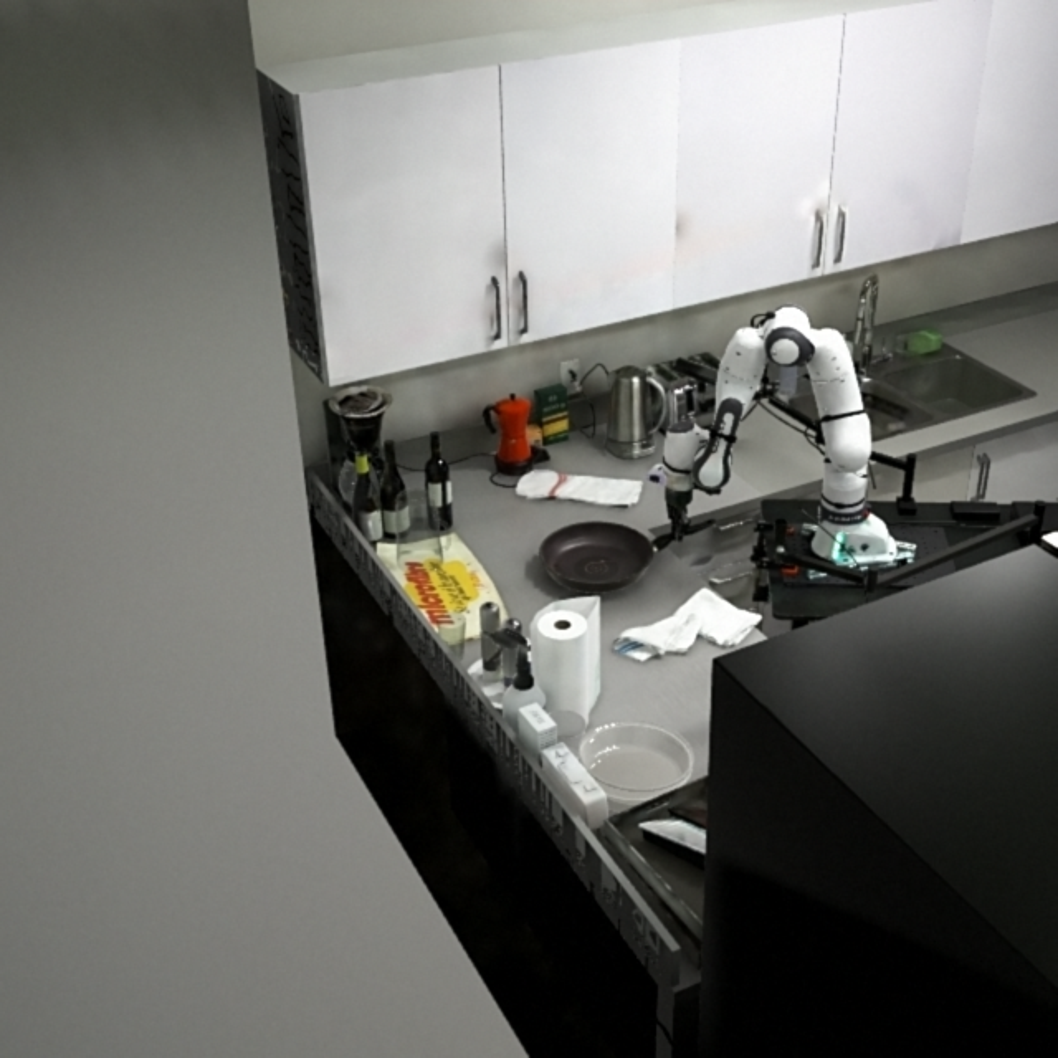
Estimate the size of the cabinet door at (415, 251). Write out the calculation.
Real span ~ 77.5 cm
Edges: (397, 77), (427, 365)
Span in pixels = sqrt((427 - 397)**2 + (365 - 77)**2) = 290 px
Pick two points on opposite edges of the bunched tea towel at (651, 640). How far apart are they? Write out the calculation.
Real span ~ 22.8 cm
Edges: (613, 650), (699, 628)
Span in pixels = sqrt((699 - 613)**2 + (650 - 628)**2) = 89 px
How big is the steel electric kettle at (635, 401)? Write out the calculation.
Real span ~ 28.7 cm
Edges: (633, 459), (637, 367)
Span in pixels = sqrt((637 - 633)**2 + (459 - 367)**2) = 92 px
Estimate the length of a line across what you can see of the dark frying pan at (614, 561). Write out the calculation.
Real span ~ 31.3 cm
Edges: (538, 557), (652, 557)
Span in pixels = 652 - 538 = 114 px
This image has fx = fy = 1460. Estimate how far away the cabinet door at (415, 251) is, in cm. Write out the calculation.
Depth = focal length * real span / span in pixels = 1460 * 77.5 / 290 = 390.2 cm
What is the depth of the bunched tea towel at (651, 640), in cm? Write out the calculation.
Depth = focal length * real span / span in pixels = 1460 * 22.8 / 89 = 374.0 cm
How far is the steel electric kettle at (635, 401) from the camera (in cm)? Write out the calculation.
Depth = focal length * real span / span in pixels = 1460 * 28.7 / 92 = 455.5 cm
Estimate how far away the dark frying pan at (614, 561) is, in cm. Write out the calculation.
Depth = focal length * real span / span in pixels = 1460 * 31.3 / 114 = 400.9 cm
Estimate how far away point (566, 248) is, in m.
4.04
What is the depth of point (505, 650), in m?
3.46
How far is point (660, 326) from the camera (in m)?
4.71
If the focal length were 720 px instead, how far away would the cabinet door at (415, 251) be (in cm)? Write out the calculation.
Depth = focal length * real span / span in pixels = 720 * 77.5 / 290 = 192.4 cm
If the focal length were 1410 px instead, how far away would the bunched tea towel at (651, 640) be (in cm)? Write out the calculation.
Depth = focal length * real span / span in pixels = 1410 * 22.8 / 89 = 361.2 cm
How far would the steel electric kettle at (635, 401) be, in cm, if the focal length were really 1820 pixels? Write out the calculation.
Depth = focal length * real span / span in pixels = 1820 * 28.7 / 92 = 567.8 cm
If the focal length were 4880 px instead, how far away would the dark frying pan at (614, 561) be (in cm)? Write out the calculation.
Depth = focal length * real span / span in pixels = 4880 * 31.3 / 114 = 1339.9 cm
